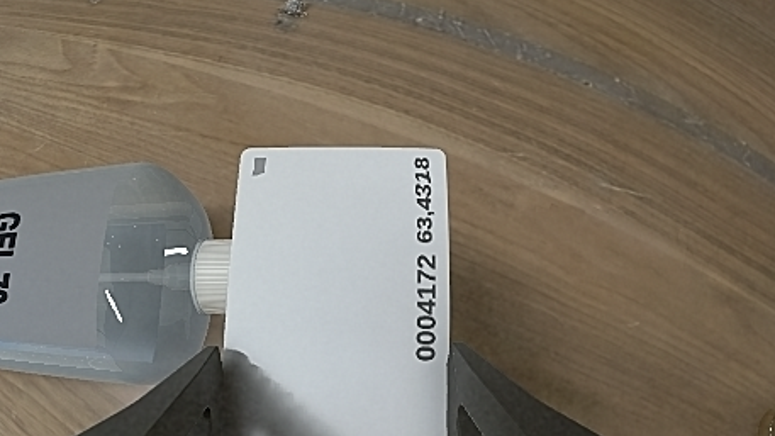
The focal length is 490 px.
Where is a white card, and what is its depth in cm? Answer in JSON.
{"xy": [341, 260], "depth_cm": 11.9}
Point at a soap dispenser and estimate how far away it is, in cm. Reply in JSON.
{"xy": [119, 263], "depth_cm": 17.0}
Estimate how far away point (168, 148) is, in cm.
26.6
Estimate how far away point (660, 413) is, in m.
0.195
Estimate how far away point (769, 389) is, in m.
0.186
